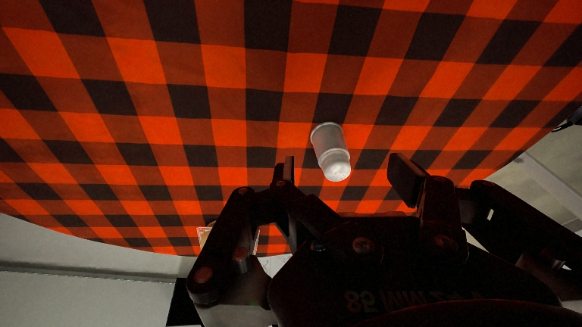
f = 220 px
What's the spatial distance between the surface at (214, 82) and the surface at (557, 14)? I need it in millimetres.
337

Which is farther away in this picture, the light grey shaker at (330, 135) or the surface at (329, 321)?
light grey shaker at (330, 135)

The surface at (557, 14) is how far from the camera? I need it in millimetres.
208

